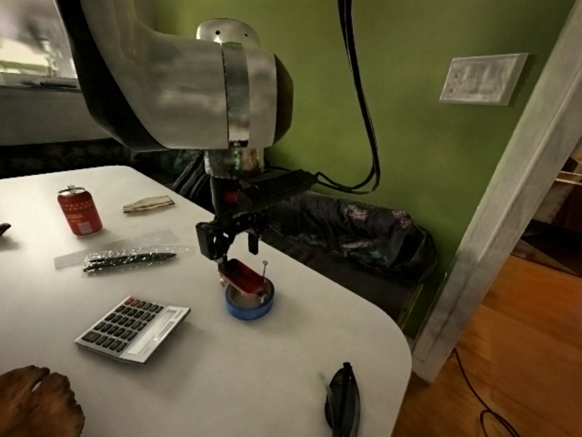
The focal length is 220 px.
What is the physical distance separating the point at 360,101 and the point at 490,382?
4.877 ft

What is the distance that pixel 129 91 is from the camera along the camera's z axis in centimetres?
16.7

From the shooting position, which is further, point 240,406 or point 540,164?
point 540,164

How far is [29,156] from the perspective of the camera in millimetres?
1323

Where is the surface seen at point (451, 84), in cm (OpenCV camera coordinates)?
(50.7, -42.4, 70.9)

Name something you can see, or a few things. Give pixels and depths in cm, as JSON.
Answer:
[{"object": "soda can", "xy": [86, 218], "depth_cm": 59.2}, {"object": "bolster cushion", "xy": [328, 221], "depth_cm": 91.2}, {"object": "sunglasses", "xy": [340, 421], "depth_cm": 24.9}, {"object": "beige scrap", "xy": [157, 203], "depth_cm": 79.2}, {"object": "red toy wagon", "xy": [241, 279], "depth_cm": 46.3}, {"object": "black cutlery", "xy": [124, 261], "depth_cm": 50.7}]

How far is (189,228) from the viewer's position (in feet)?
2.239

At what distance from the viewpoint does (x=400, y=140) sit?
853mm

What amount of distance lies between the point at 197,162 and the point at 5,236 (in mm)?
694

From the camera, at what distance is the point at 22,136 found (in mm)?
1407

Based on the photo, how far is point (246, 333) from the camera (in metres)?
0.385

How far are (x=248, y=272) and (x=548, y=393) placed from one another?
151.9 centimetres

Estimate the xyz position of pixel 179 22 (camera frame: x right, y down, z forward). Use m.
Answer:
(-0.753, -1.324, 1.516)

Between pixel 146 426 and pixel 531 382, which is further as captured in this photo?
pixel 531 382

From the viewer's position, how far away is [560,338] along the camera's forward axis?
127.2 cm

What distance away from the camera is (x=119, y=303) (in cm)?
42.4

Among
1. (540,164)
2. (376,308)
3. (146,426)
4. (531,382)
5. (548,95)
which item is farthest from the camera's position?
(531,382)

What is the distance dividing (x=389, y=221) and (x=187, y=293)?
667mm
